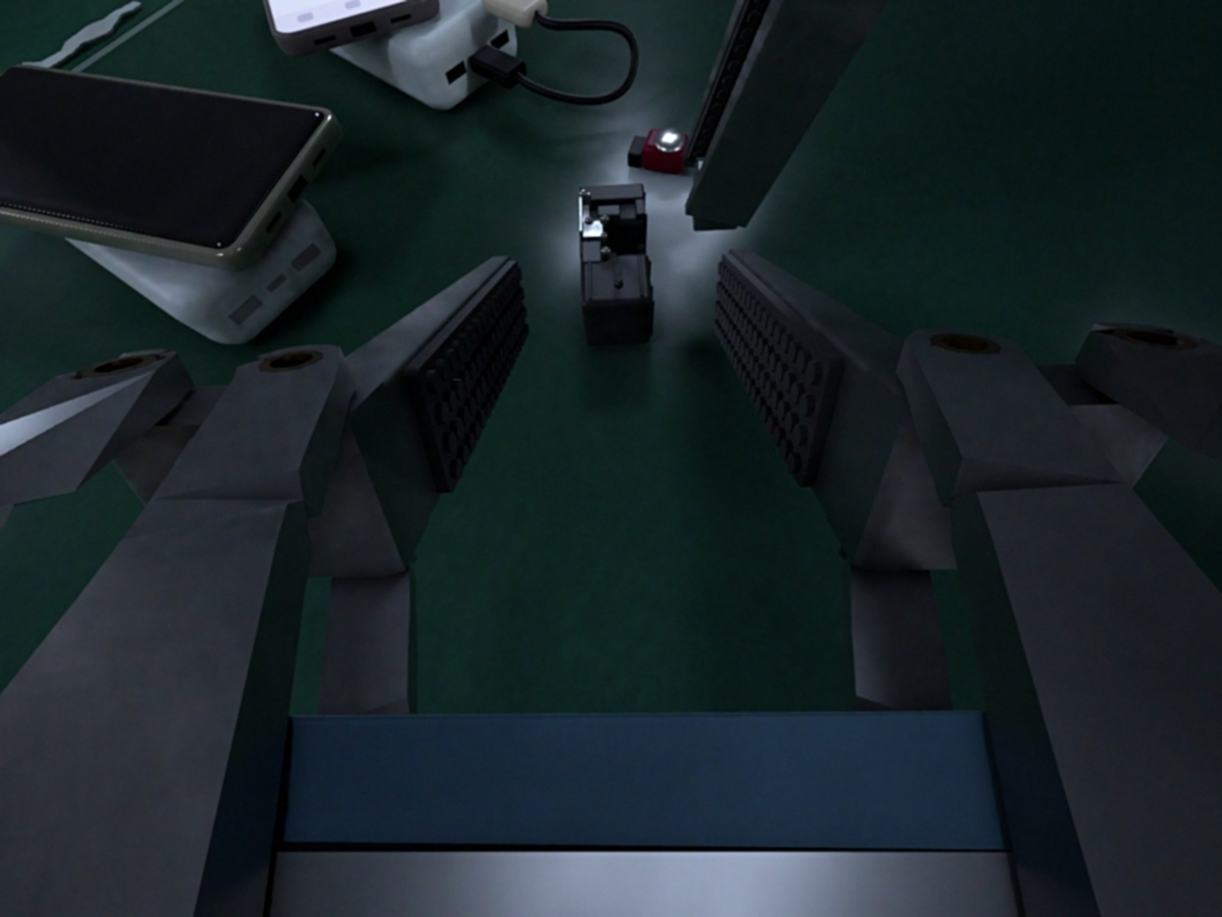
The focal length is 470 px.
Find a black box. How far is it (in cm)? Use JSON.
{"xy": [620, 297], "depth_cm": 16.9}
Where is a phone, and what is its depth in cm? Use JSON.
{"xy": [245, 179], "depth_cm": 17.8}
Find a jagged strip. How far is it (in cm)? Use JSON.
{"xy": [107, 28], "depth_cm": 29.2}
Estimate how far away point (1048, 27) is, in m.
0.26
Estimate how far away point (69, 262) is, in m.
0.22
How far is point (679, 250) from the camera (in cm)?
21.1
